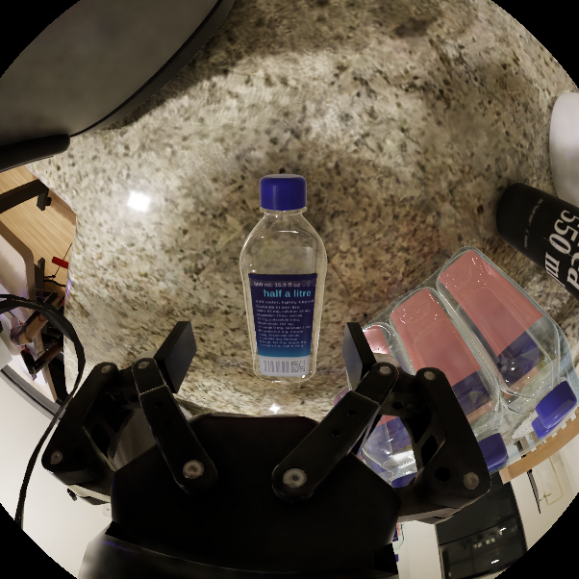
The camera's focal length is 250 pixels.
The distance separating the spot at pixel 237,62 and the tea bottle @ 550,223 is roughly 0.273 meters.
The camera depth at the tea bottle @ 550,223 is 0.110 meters.
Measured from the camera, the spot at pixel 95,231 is 0.195 meters away.
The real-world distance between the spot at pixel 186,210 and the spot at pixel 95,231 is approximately 0.114 meters.
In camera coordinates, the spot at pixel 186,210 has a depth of 0.189 meters.
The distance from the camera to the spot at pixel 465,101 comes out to 0.127 meters.
